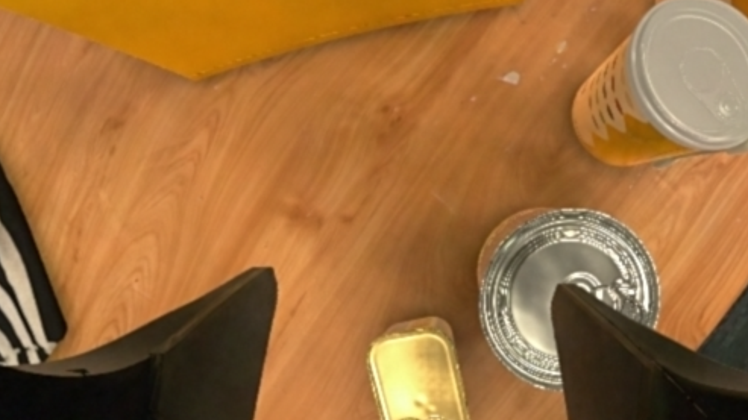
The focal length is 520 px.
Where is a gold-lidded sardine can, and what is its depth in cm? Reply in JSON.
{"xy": [416, 391], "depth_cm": 31.3}
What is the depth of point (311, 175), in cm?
34.5
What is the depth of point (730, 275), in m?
0.333
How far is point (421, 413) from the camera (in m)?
0.315
